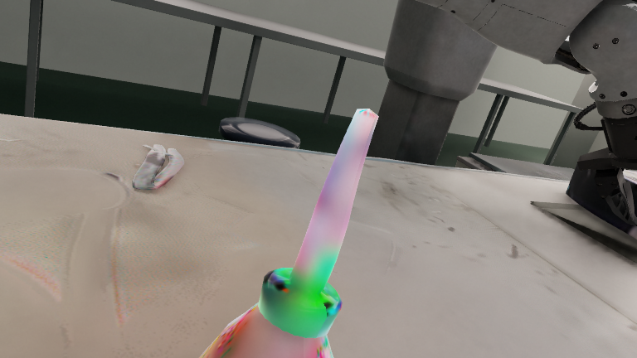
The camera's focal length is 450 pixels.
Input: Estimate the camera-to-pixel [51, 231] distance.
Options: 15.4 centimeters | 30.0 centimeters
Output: 30.0 centimeters
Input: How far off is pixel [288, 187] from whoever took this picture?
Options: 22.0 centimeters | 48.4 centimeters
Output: 48.4 centimeters
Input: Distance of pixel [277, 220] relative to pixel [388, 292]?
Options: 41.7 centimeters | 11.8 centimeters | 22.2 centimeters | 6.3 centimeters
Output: 11.8 centimeters
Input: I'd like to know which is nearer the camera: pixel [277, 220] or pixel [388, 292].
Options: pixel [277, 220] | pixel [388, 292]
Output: pixel [388, 292]
